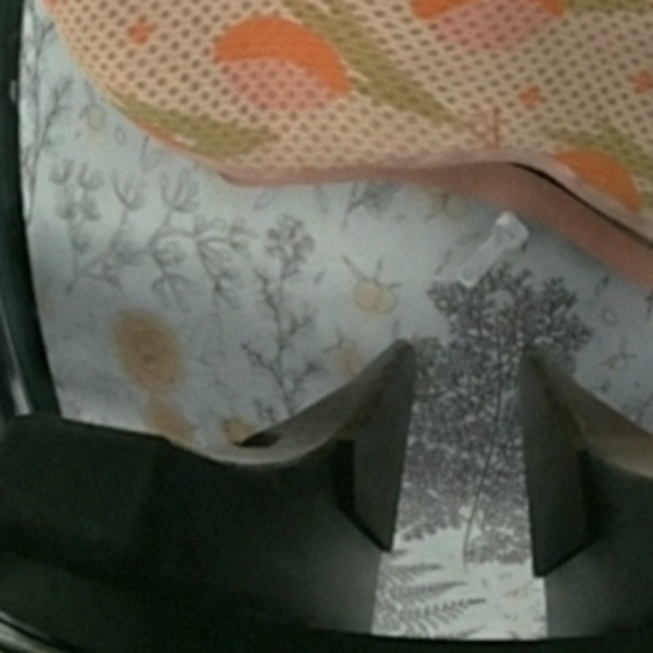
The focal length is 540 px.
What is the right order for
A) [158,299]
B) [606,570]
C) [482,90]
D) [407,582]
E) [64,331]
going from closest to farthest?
[606,570] < [482,90] < [158,299] < [64,331] < [407,582]

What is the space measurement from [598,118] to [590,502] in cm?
9.4

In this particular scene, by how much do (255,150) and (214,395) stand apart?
0.12m

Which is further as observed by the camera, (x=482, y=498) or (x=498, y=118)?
(x=482, y=498)

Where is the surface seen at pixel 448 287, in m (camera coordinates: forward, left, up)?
(0.175, -0.041, 0.013)

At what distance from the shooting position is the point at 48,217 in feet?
0.69

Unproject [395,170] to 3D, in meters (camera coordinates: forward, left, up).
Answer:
(0.134, -0.017, 0.040)

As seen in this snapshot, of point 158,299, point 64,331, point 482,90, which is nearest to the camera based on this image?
point 482,90

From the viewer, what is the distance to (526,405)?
0.12 metres

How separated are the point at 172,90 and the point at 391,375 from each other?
0.09 meters

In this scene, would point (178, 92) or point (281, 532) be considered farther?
point (178, 92)

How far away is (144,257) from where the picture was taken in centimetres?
20.4

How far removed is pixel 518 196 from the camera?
0.458 ft

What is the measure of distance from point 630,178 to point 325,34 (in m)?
0.09

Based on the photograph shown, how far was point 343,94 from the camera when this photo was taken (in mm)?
118

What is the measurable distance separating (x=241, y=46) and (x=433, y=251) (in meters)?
0.09

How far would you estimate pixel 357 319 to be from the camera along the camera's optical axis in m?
0.19

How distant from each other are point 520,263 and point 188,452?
145 mm

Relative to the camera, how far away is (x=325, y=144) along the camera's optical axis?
12.8 cm

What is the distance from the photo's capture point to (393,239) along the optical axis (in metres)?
0.17

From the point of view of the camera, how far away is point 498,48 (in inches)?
4.05

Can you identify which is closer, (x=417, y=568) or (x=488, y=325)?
(x=488, y=325)

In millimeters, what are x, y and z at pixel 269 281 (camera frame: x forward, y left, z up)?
(193, 21, 16)
